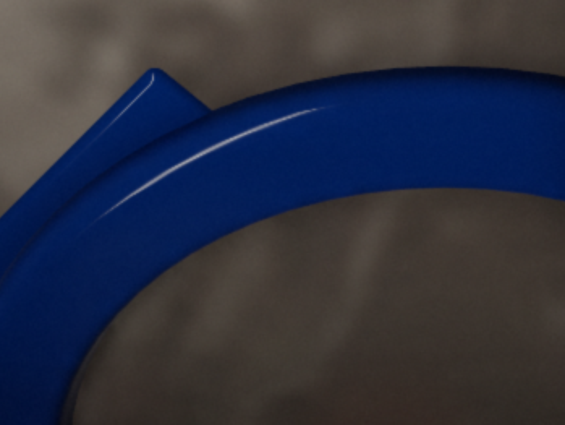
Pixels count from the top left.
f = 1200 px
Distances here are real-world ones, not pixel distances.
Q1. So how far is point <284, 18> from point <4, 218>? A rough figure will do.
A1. 3 centimetres

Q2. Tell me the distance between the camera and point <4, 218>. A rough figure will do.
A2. 9 centimetres

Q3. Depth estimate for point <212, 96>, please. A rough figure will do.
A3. 9 centimetres

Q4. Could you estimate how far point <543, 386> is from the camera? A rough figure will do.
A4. 10 centimetres

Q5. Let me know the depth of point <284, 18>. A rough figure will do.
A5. 8 centimetres

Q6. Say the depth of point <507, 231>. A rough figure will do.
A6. 9 centimetres

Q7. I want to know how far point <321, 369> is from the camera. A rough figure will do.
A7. 10 centimetres

